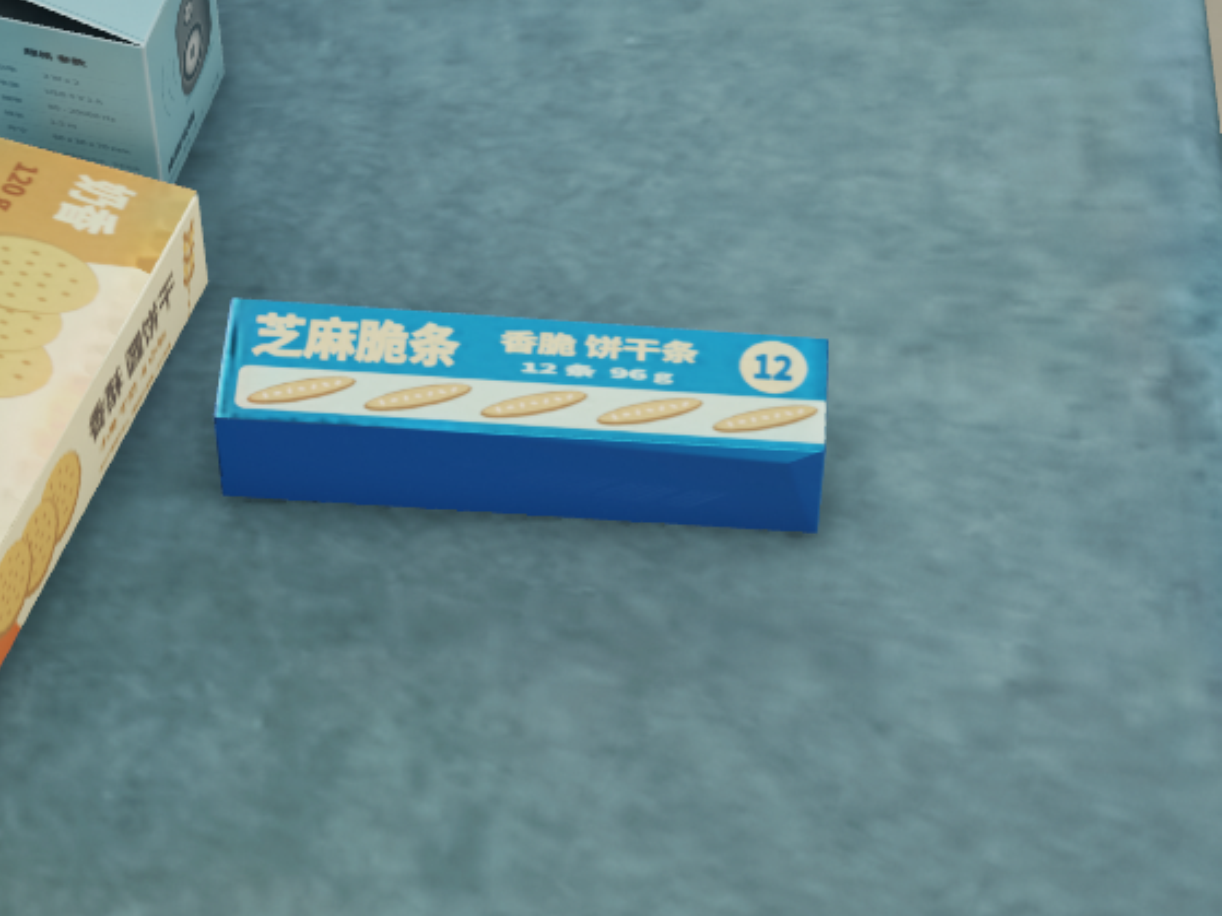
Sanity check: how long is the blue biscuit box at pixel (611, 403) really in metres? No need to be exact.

0.2 metres.

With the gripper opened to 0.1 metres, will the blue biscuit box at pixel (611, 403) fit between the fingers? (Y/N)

Y.

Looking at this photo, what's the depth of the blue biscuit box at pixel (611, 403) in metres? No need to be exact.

1.2 metres.

